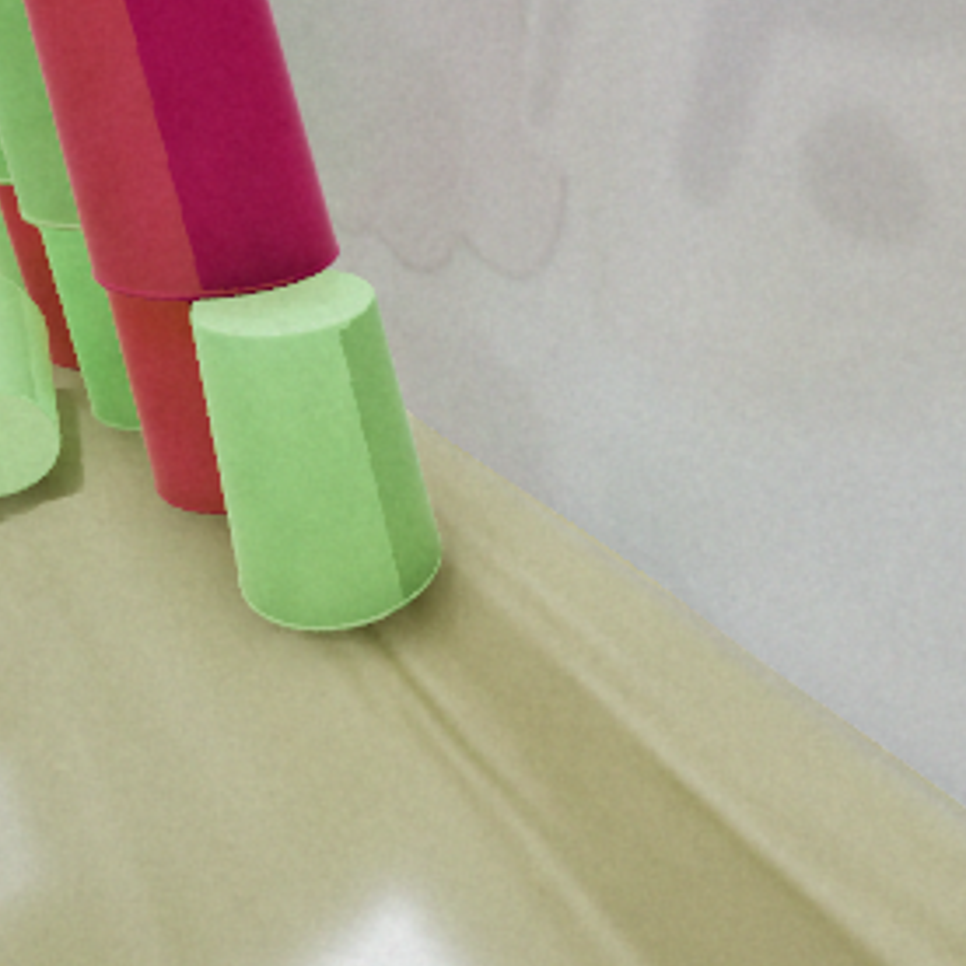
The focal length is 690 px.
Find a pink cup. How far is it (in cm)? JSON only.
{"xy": [197, 127], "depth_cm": 14.4}
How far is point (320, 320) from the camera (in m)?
0.15
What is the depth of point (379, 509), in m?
0.18
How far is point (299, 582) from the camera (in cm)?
18.2
